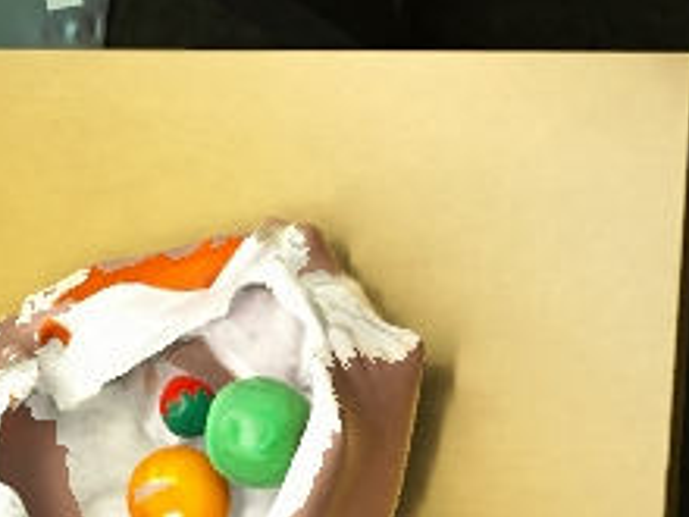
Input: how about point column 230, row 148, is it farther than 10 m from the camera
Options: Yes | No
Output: No
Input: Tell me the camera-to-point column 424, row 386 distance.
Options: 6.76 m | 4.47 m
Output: 4.47 m
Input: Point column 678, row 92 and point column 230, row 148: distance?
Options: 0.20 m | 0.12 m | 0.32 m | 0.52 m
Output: 0.32 m
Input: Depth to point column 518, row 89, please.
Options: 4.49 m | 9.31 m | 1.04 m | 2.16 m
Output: 4.49 m
